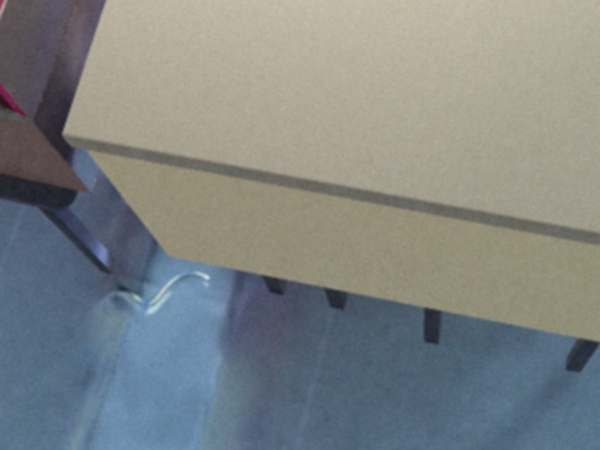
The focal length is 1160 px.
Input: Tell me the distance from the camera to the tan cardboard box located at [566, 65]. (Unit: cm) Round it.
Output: 110 cm
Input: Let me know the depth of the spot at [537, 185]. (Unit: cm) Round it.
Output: 107 cm
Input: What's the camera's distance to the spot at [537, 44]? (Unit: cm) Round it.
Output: 111 cm
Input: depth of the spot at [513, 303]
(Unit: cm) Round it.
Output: 140 cm
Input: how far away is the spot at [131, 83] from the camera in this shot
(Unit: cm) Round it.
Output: 115 cm
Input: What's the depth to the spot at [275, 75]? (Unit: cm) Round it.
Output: 113 cm
